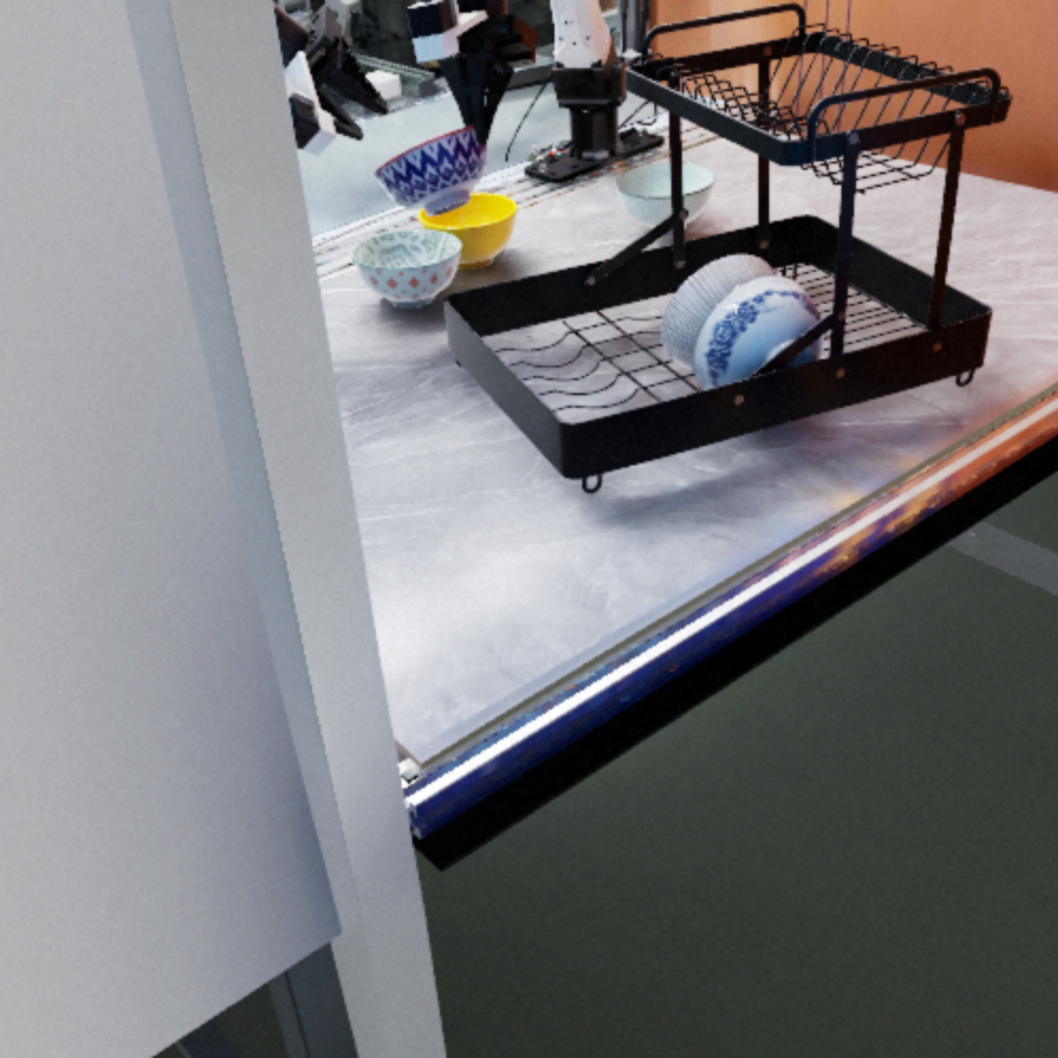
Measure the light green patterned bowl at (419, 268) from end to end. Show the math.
Real size ≈ 10.4 cm
Endpoints: (357, 268), (456, 268)
Size in the image = 456 − 357 = 99 px
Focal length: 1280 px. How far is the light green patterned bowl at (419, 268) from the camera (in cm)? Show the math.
Distance from the camera = focal length × real size / size in the image = 1280 × 10.4 / 99 = 134.5 cm
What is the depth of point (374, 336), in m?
1.333
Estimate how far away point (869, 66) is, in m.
1.137
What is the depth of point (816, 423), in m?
1.106
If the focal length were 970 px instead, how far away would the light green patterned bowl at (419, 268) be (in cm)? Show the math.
Distance from the camera = focal length × real size / size in the image = 970 × 10.4 / 99 = 101.9 cm
